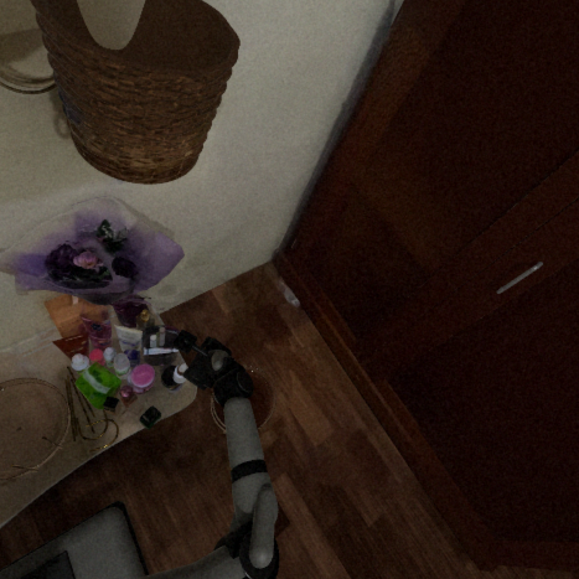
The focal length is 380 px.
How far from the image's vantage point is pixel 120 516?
1.158 meters

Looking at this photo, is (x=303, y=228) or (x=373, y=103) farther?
(x=303, y=228)

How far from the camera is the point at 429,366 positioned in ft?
4.229

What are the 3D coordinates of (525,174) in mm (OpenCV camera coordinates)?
(543, -268, 822)

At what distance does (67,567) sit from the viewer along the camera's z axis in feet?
3.495

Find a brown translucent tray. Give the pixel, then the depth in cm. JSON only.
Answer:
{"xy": [11, 430], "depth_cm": 106.7}

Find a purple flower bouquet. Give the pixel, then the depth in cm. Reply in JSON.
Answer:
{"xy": [86, 243], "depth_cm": 92.9}

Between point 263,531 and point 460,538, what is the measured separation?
1212 millimetres

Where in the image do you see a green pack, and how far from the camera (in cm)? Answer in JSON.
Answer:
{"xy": [97, 383], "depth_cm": 110.0}

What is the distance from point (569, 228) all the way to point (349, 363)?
100.0 cm

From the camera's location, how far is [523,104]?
770 millimetres

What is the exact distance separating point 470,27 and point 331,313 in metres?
1.086

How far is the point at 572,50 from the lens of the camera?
0.670 meters

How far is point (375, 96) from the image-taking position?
1041 millimetres

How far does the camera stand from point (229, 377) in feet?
2.549

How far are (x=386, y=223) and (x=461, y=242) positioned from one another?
26.2cm

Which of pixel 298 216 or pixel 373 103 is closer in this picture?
pixel 373 103

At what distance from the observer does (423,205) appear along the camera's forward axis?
1.068 m

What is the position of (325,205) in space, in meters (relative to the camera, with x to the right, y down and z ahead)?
(0.143, -0.321, 1.386)

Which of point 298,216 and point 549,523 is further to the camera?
point 298,216
